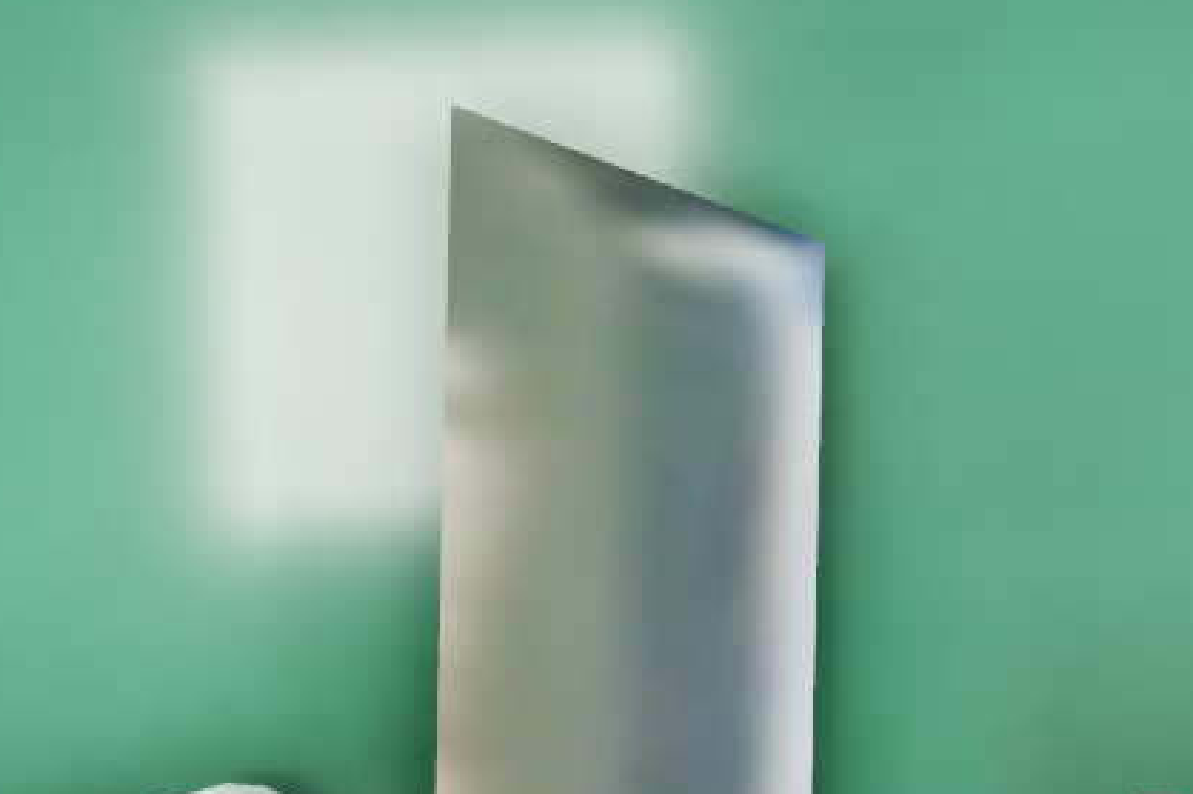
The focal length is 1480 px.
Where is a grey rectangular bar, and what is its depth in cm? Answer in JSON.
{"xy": [572, 772], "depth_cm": 14.6}
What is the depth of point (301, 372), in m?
0.163
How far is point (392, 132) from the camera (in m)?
0.164
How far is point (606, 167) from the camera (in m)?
0.149
